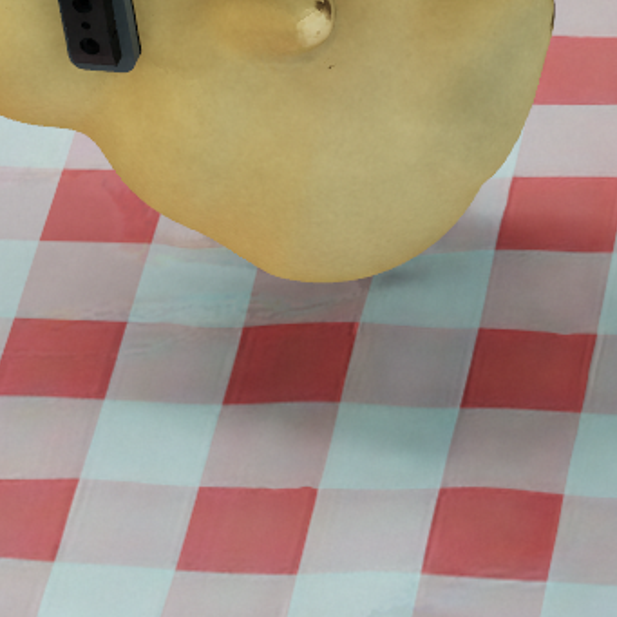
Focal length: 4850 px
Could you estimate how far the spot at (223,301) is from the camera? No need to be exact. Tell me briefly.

1.6 meters or so.

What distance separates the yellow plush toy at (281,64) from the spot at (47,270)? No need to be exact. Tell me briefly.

Just about 0.2 meters.

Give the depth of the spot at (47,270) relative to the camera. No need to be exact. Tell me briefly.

The depth is 1.7 meters.

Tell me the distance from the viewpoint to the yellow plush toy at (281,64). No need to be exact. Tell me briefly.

The depth is 1.5 meters.

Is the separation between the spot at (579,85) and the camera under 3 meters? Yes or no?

Yes.

